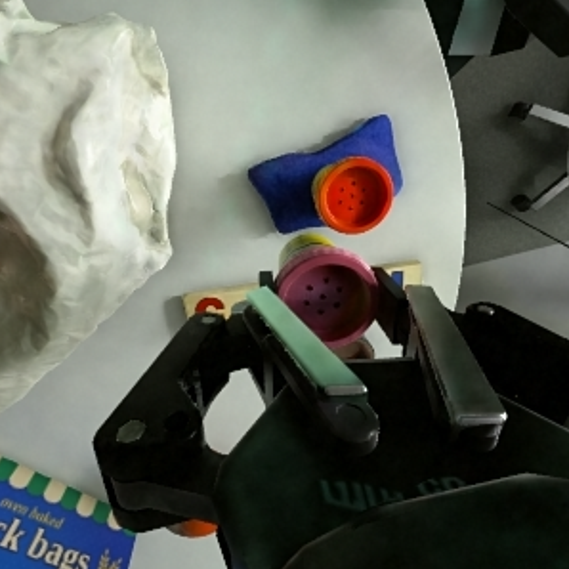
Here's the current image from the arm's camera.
camera range gap the point at (105, 331) over the point at (289, 104) (mm) = 61
camera range gap the point at (524, 92) over the point at (256, 445) (mm) = 1192
camera range gap the point at (155, 52) over the point at (382, 443) (mm) = 95
the point at (325, 163) distance from viewpoint (mm) = 248
spatial distance the point at (289, 104) to the point at (256, 445) (mm) = 245
